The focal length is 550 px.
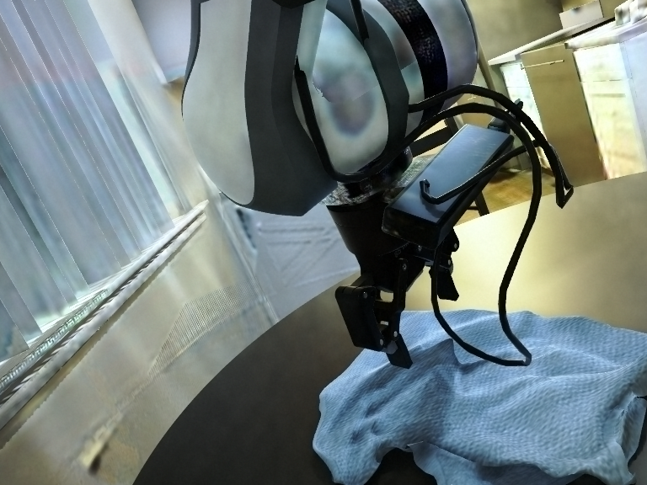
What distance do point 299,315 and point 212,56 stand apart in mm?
765

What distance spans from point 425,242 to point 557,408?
0.663ft

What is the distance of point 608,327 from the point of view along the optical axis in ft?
1.734

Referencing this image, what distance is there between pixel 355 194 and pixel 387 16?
0.152 metres

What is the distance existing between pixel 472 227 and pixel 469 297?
315mm

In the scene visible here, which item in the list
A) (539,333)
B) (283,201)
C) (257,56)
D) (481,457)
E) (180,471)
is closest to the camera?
(257,56)

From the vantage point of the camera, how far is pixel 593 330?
535 mm

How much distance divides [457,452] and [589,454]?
0.353ft

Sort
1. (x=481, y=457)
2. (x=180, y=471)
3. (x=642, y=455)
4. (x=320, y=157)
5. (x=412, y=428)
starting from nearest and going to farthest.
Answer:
(x=320, y=157)
(x=642, y=455)
(x=481, y=457)
(x=412, y=428)
(x=180, y=471)

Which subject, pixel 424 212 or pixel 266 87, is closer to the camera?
pixel 266 87

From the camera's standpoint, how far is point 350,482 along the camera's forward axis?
496 mm

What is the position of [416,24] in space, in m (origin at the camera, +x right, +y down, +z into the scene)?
(0.049, -0.114, 0.288)

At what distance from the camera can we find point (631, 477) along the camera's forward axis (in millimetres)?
382

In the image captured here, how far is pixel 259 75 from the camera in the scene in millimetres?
229

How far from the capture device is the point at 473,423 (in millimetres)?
483

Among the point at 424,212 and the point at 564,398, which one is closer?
the point at 424,212

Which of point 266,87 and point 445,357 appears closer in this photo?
point 266,87

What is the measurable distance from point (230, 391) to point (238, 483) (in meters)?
0.226

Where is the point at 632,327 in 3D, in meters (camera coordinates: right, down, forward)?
(0.318, 0.087, 0.552)

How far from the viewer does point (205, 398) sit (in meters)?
0.810

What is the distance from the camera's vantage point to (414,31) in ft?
0.944

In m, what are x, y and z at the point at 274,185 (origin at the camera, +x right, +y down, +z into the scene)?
(-0.024, -0.028, 0.275)

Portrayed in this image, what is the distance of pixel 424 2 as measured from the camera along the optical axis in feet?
0.958
